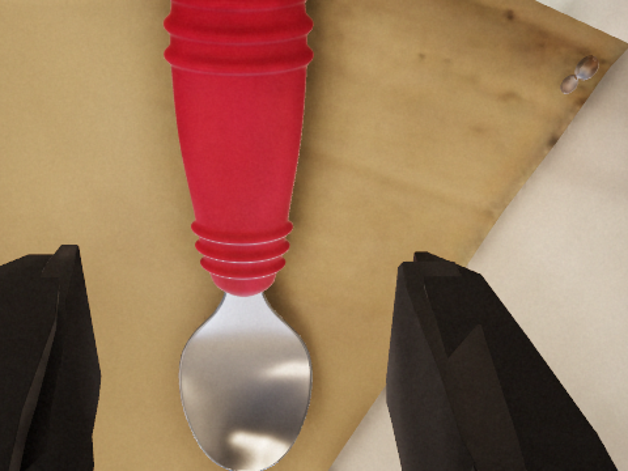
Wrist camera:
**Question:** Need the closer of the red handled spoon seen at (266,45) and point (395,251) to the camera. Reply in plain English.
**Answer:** the red handled spoon seen at (266,45)

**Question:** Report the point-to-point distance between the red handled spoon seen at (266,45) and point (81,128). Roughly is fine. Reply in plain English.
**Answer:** 4 cm

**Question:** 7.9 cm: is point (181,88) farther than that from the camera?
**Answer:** Yes.

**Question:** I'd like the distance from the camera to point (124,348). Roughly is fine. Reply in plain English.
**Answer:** 19 cm or so.

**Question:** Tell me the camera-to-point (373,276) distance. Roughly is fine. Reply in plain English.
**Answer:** 18 cm or so.

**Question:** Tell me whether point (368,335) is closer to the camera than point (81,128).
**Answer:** No.

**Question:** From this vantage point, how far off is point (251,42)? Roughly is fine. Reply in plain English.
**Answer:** 14 cm, roughly.

